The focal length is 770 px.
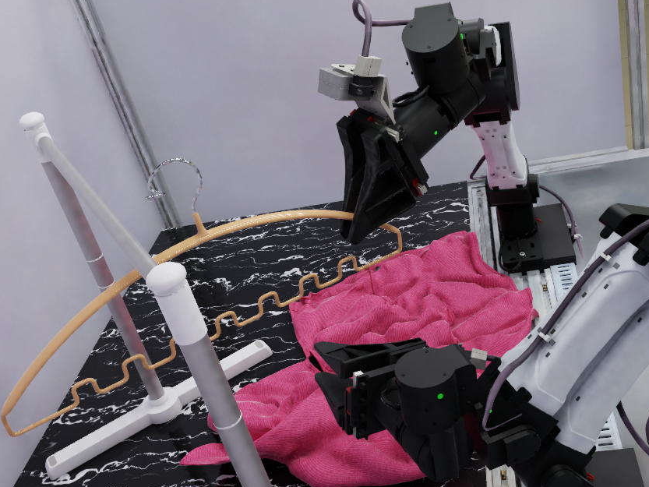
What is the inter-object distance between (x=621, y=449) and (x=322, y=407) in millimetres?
391

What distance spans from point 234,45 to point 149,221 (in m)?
0.445

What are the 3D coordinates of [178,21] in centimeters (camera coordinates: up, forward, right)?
(45.1, 159.2, -29.4)

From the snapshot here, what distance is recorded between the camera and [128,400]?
1.303m

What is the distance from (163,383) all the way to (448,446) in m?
0.709

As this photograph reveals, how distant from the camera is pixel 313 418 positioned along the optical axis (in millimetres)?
1053

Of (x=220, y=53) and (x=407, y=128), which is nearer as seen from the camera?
(x=407, y=128)

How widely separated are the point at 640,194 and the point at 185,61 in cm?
95.6

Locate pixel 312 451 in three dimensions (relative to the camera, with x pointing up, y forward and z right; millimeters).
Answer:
(-283, 1063, -15)

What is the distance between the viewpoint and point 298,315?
4.455 ft

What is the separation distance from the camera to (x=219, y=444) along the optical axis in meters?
1.139

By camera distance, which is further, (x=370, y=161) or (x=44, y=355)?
(x=370, y=161)

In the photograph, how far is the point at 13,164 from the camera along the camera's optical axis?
132.6 centimetres

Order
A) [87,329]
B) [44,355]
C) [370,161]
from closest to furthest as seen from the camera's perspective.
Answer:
[44,355] → [370,161] → [87,329]

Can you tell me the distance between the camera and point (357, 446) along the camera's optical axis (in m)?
1.025

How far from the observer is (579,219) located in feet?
4.630

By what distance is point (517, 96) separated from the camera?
107.5 cm
